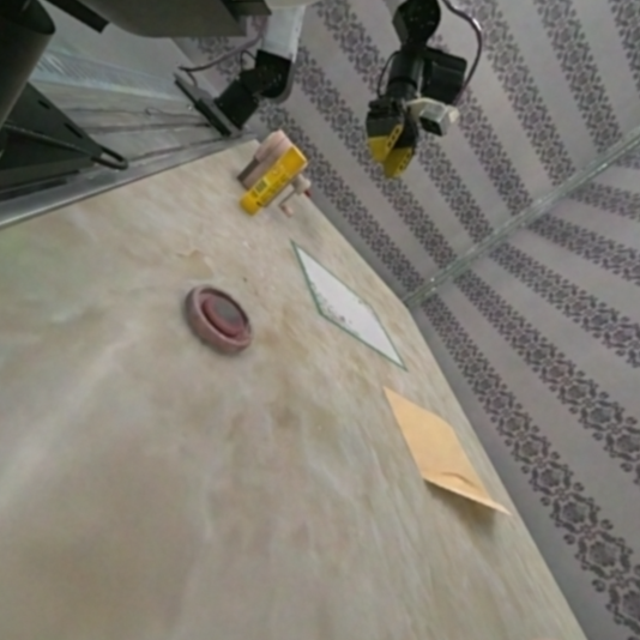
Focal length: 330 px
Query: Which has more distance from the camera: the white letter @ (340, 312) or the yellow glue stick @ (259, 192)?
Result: the white letter
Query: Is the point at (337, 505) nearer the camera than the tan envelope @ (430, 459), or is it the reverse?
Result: the point at (337, 505)
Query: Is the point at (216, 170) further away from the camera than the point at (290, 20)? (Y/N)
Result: N
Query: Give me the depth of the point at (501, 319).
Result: around 0.903 m
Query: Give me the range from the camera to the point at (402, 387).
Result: around 0.479 m
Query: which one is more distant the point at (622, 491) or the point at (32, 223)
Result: the point at (622, 491)
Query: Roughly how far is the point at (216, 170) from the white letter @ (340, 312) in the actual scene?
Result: around 0.249 m
